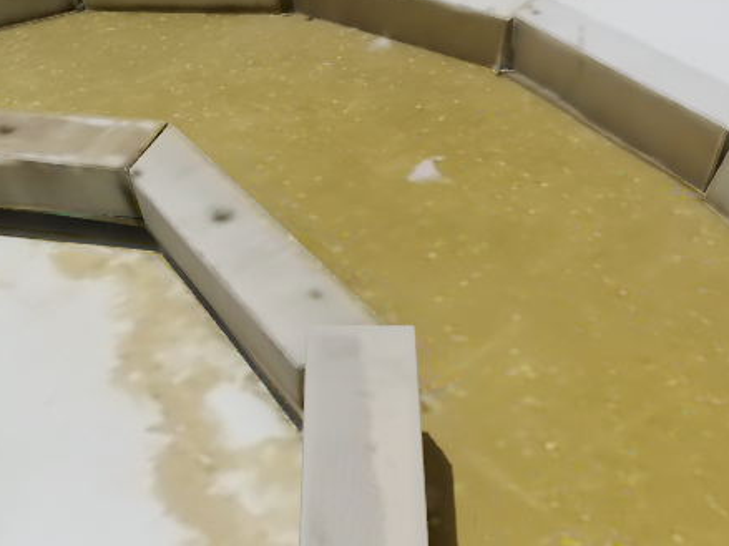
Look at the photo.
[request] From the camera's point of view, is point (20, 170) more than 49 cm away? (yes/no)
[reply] no
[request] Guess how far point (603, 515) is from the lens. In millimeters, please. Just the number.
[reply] 205
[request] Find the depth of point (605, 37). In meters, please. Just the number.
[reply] 0.333
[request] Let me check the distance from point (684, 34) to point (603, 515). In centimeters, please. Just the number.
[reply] 29.6
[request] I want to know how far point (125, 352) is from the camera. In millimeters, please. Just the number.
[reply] 262
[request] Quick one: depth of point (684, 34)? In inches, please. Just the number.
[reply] 16.6
